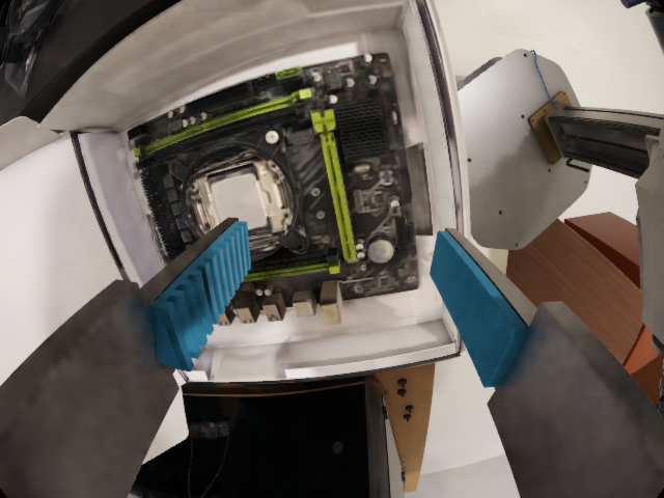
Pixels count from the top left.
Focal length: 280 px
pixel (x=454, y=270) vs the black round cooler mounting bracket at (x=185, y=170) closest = pixel (x=454, y=270)
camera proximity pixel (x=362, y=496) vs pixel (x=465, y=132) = pixel (x=362, y=496)
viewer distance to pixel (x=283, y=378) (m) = 0.224
